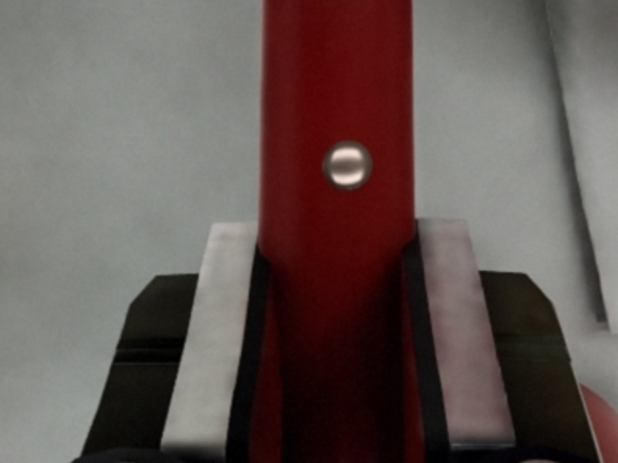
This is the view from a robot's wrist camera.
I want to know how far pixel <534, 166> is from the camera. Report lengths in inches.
9.7 in.
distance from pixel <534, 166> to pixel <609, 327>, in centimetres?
4.2 cm.
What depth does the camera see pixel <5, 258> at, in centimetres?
25.8 cm.
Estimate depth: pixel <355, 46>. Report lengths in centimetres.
9.9 cm.
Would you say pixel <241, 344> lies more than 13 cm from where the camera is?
Nope.
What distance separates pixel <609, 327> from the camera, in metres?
0.256 m.
